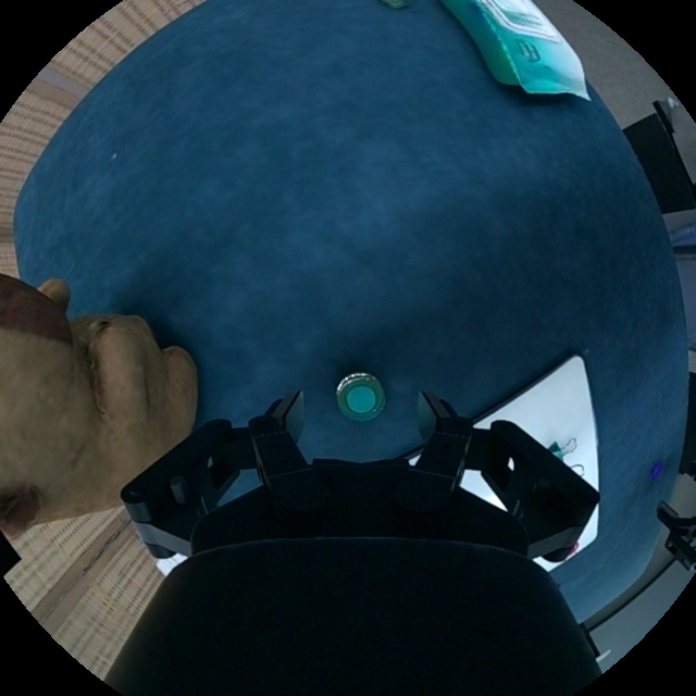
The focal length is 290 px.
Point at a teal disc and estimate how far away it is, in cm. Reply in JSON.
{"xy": [358, 389], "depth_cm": 17.7}
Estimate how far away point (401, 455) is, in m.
0.20
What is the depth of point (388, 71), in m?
0.14
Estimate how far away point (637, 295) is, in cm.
16.5
